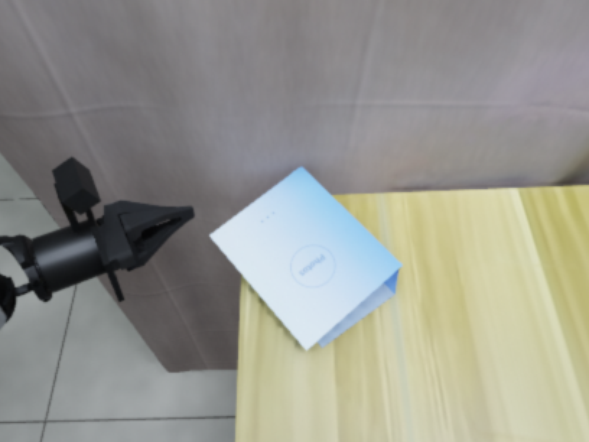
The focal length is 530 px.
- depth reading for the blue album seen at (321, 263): 507mm.
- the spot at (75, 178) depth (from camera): 448mm.
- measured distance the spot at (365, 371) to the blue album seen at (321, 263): 106mm.
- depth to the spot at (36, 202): 1490mm.
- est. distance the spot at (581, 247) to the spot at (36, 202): 1396mm.
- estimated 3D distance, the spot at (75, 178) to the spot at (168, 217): 112mm.
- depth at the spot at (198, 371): 1233mm.
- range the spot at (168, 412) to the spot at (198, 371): 106mm.
